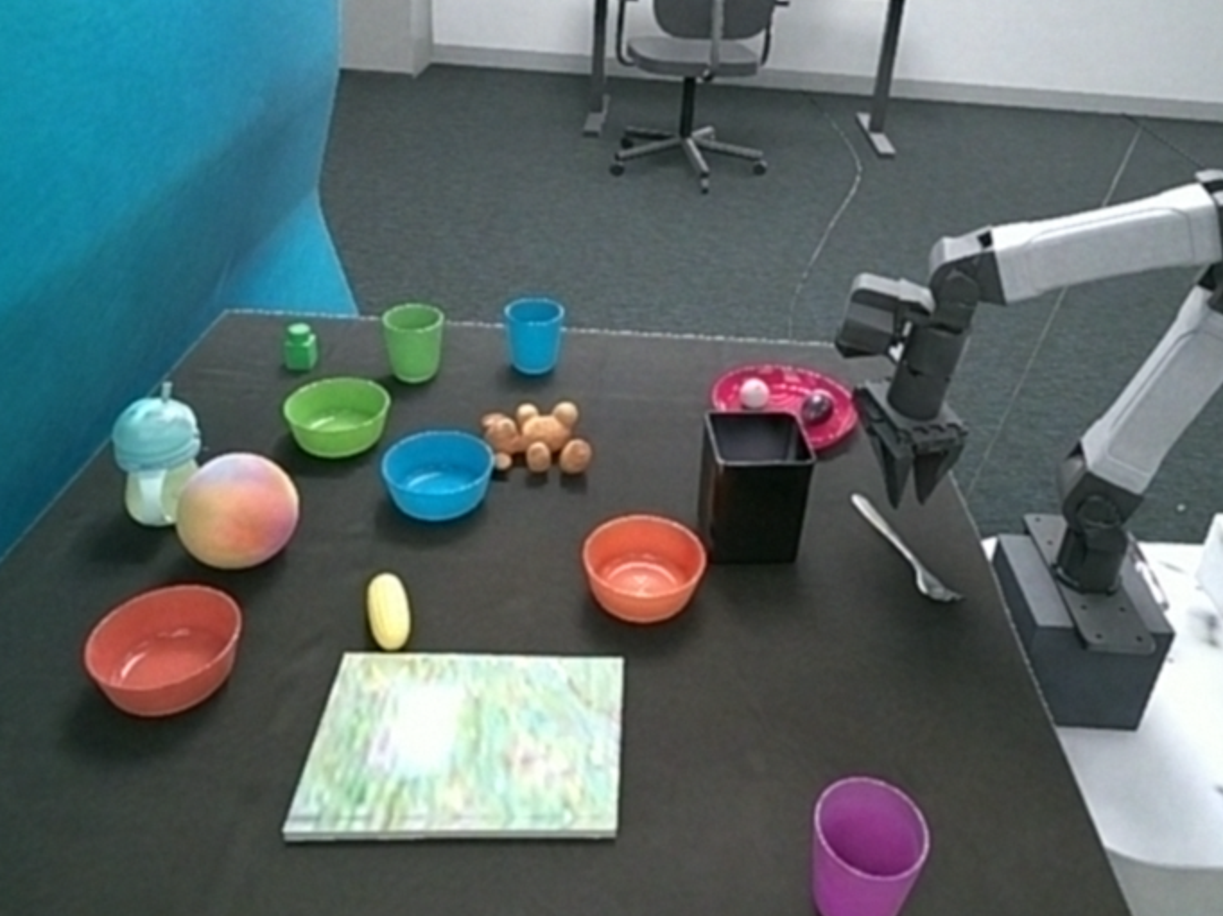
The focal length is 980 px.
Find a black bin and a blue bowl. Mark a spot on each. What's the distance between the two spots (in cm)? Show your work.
Black bin: at (739, 484), depth ≈ 97.0 cm
Blue bowl: at (443, 486), depth ≈ 110.0 cm
Offset in the image plane ≈ 32.2 cm
Depth offset = 110.0 − 97.0 = 13.0 cm
Straight-line distance = √(offset in the image plane² + depth offset²) = √(32.2² + 13.0²) = 34.7 cm
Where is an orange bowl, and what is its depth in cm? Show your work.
Location: (637, 561)
Edge pixels: (586, 569), (702, 569)
Size in pixels = 702 − 586 = 116 px
Physical size ≈ 11.3 cm
Depth = focal length × physical size / size in pixels = 980 × 11.3 / 116 = 95.5 cm
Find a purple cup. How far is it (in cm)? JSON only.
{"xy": [874, 861], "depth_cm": 71.8}
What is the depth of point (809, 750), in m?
0.822
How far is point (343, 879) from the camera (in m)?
0.695
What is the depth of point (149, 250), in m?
1.153
